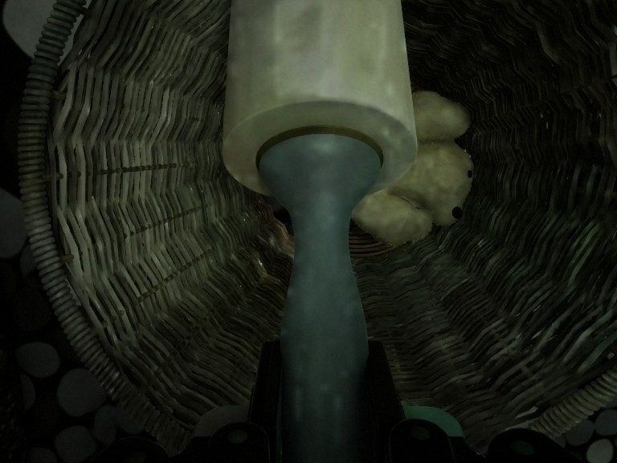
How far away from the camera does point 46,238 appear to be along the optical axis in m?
0.210

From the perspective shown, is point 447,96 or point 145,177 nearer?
point 145,177

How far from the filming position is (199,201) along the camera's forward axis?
0.344 metres

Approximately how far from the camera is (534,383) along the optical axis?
9.06 inches

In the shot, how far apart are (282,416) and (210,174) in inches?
10.24

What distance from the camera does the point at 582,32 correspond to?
21.8cm

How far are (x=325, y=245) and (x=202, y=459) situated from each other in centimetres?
6.3

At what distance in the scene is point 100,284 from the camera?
0.242 metres

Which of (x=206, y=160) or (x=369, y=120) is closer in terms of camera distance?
(x=369, y=120)

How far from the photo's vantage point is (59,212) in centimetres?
22.4

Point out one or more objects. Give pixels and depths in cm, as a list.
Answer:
- wicker basket (205, 213): 35.0 cm
- lint roller (283, 135): 14.1 cm

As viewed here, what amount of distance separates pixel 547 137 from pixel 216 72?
207 mm

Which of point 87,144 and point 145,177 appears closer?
point 87,144

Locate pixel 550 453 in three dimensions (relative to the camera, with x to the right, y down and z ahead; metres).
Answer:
(0.045, 0.041, 0.091)

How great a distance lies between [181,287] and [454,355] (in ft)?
0.553

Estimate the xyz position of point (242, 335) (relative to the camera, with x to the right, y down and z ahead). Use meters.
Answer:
(-0.042, 0.065, 0.307)

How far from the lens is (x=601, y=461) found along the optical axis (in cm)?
47.6

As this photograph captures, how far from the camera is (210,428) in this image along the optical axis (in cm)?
10.7
